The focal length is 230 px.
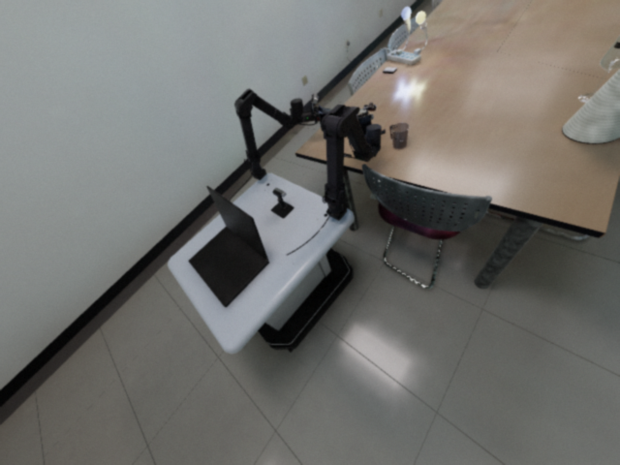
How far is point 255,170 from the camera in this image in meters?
1.322

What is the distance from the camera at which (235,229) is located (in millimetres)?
1113

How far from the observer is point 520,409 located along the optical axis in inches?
41.42

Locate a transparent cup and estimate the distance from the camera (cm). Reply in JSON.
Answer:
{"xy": [399, 137], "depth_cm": 109.9}

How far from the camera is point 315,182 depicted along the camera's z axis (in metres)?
2.324

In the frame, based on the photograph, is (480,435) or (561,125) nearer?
(561,125)

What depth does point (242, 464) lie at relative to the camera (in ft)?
4.040

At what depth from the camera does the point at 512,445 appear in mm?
1000

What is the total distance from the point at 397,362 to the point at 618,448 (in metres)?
0.835

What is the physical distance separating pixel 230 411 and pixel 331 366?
0.674m

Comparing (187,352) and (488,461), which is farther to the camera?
(187,352)

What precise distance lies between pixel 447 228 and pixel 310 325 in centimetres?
97.6

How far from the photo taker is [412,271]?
1.544m

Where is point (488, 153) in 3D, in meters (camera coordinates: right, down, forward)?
(0.764, -0.338, 0.987)

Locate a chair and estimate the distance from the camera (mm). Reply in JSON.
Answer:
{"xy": [417, 206], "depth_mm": 1016}

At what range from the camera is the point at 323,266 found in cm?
146.9

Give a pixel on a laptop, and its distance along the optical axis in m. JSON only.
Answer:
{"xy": [238, 259], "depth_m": 1.077}

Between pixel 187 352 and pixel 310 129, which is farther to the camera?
pixel 310 129

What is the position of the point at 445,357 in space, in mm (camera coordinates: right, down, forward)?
(724, 672, 1236)

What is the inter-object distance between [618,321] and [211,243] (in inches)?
80.42
